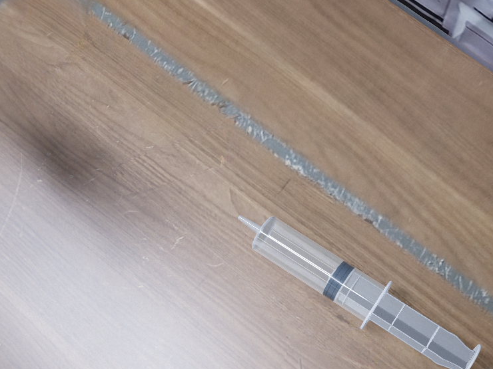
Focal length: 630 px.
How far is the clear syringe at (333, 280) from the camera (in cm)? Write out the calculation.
Physical size ≈ 28.2 cm
Endpoints: (255, 236), (474, 360)
Size in the image = √((474 − 255)² + (360 − 236)²) = 252 px
Distance from the camera = focal length × physical size / size in the image = 630 × 28.2 / 252 = 70.5 cm
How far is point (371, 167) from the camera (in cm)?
79.4
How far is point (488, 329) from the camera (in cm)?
73.5
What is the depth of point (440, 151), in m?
0.797
